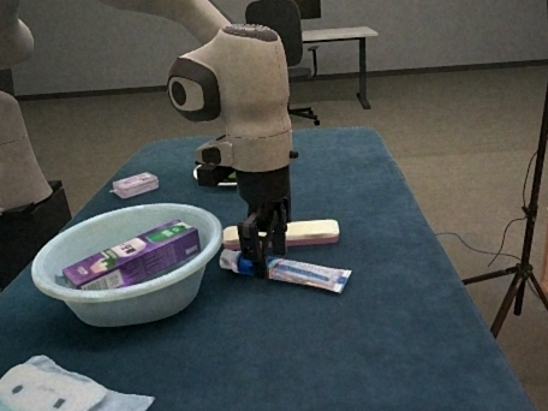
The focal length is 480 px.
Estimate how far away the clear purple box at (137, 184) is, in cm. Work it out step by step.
Actual size ≈ 10.0 cm
Endpoints: (113, 192), (157, 178)
Size in pixels = √((157 − 113)² + (192 − 178)²) = 46 px
Distance = focal length × actual size / size in pixels = 480 × 10.0 / 46 = 104.3 cm
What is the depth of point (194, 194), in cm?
104.3
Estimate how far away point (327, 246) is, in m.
0.795
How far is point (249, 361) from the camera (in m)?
0.563
